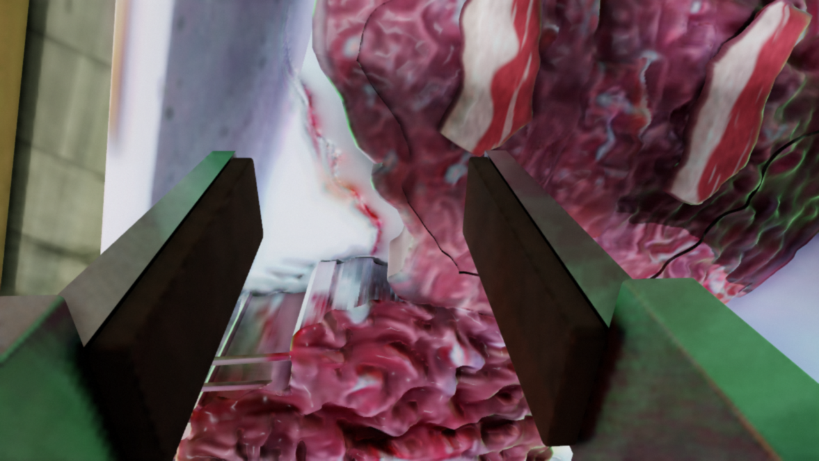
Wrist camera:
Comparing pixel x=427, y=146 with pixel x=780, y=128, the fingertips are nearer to pixel x=427, y=146.
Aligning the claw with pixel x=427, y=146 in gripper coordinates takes 1.9 cm to the right and 1.1 cm down.
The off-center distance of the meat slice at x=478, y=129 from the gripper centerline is 3.2 cm to the right.
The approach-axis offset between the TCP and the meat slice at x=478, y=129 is 5.2 cm.
